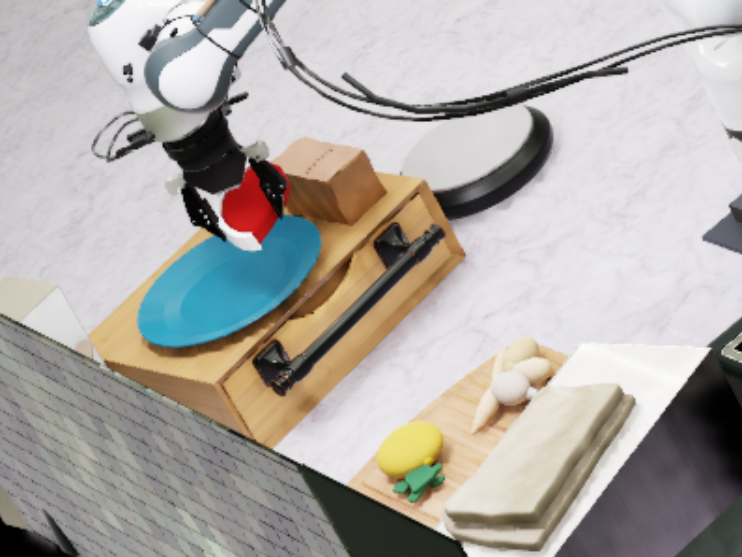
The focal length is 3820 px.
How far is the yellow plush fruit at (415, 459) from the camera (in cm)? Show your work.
Real size ~ 7.4 cm
Opposite edges: (388, 476), (442, 443)
Size in the image = sqrt((442 - 388)**2 + (476 - 443)**2) = 63 px
Distance from the camera = focal length * real size / size in the image = 3820 * 7.4 / 63 = 448.7 cm
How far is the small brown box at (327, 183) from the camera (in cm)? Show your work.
Real size ~ 9.6 cm
Opposite edges: (321, 218), (336, 144)
Size in the image = sqrt((336 - 321)**2 + (218 - 144)**2) = 76 px
Distance from the camera = focal length * real size / size in the image = 3820 * 9.6 / 76 = 482.5 cm
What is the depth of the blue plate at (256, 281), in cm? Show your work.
Real size ~ 25.9 cm
Opposite edges: (140, 334), (317, 228)
Size in the image = sqrt((317 - 140)**2 + (334 - 228)**2) = 206 px
Distance from the camera = focal length * real size / size in the image = 3820 * 25.9 / 206 = 480.3 cm
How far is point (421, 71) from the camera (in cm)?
533.0
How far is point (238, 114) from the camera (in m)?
5.477
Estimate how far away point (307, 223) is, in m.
4.808
